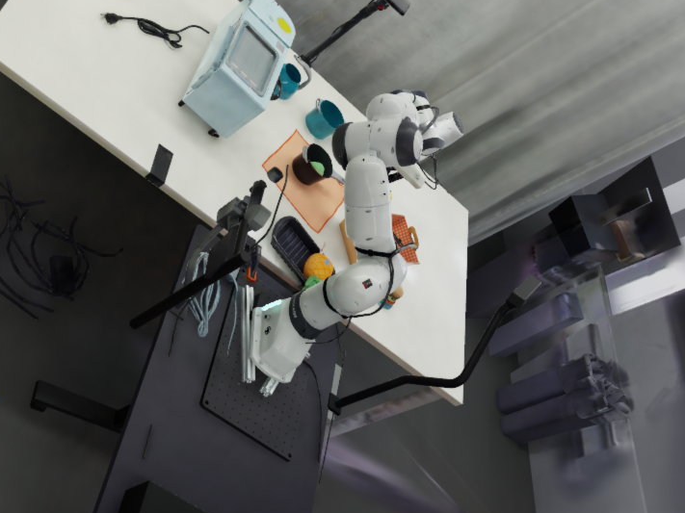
How much distance separates the camera from the black saucepan located at [303, 172], in cm? -> 257 cm
How much distance separates the camera from the black tray located at [292, 242], in cm? -> 245 cm
How much distance separates the camera from the teal pot located at [315, 119], in cm? -> 273 cm
How much distance separates the camera from the light blue toaster oven located at [209, 97], in cm? -> 227 cm
